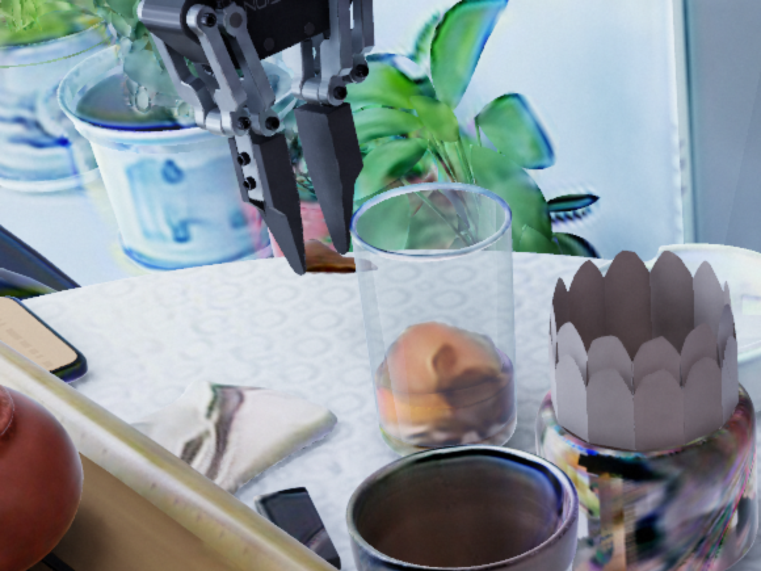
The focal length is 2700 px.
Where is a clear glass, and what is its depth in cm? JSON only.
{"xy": [461, 251], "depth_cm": 93.5}
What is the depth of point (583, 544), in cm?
90.8
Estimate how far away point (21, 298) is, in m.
1.207
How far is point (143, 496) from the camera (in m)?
0.863
